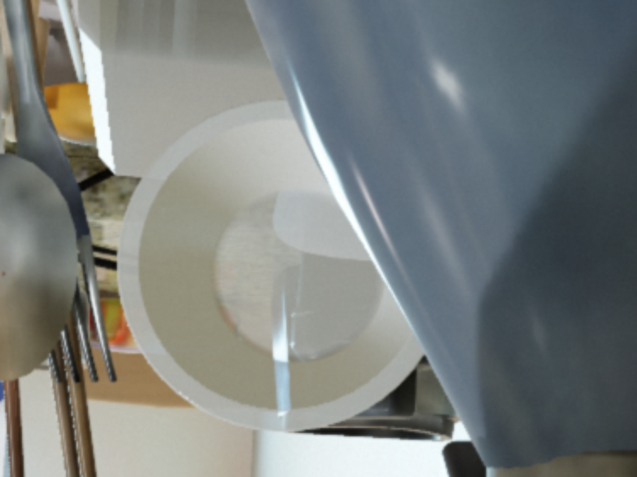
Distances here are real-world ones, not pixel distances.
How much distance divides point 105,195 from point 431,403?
0.288 m

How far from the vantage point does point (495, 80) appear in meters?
0.133

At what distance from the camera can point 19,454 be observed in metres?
0.467

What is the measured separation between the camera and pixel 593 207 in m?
0.134

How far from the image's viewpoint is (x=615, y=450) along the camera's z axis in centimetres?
13.5

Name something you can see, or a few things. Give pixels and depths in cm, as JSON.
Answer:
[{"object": "fork", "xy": [39, 148], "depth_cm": 37.8}]

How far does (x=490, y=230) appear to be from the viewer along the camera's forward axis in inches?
5.35

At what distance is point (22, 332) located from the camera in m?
0.373

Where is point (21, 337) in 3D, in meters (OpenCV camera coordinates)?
(-0.083, 0.028, 0.373)

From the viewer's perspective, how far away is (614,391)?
135mm

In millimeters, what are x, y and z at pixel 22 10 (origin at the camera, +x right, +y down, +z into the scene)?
(-82, -63, 368)

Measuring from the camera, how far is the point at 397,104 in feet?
0.444

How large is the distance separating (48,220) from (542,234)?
0.255 metres
